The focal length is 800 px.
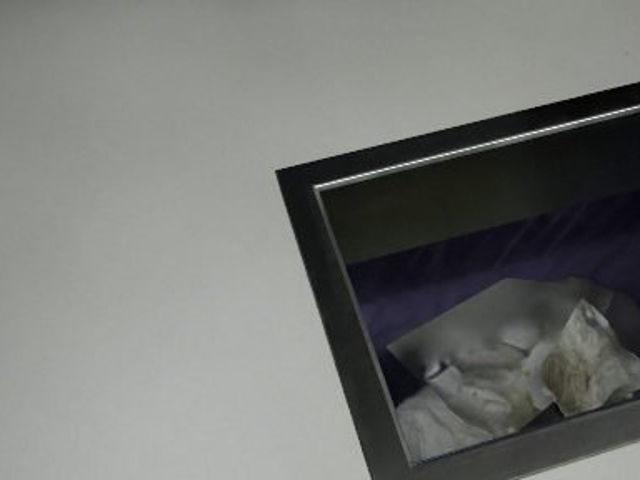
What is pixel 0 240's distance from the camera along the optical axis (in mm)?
405

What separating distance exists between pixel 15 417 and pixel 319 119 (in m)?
0.215

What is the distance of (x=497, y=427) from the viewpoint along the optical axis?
1.829 ft

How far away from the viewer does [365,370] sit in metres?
0.350

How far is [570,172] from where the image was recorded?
0.463 meters

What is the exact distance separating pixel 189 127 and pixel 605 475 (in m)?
0.273

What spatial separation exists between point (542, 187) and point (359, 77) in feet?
0.409

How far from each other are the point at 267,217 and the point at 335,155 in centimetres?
5.2

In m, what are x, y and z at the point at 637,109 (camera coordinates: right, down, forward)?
(0.173, -0.071, 0.434)

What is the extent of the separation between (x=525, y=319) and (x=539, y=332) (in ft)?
0.047

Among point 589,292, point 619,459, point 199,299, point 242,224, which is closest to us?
point 619,459

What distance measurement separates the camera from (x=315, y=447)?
333 millimetres

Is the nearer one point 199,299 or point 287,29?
point 199,299

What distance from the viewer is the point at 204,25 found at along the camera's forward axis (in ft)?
1.618

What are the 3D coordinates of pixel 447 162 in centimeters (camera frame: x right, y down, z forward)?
(6.7, -4.1, 42.3)

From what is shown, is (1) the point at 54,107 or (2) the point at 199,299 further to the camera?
(1) the point at 54,107

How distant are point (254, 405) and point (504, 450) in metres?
0.106

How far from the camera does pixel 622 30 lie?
471 mm

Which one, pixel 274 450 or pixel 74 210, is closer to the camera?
pixel 274 450

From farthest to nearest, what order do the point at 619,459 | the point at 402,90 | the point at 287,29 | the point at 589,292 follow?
the point at 589,292 > the point at 287,29 > the point at 402,90 > the point at 619,459

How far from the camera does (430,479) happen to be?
32.1 centimetres

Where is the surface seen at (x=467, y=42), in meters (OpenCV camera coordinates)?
(0.087, -0.117, 0.472)

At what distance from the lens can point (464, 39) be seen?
47.4 centimetres
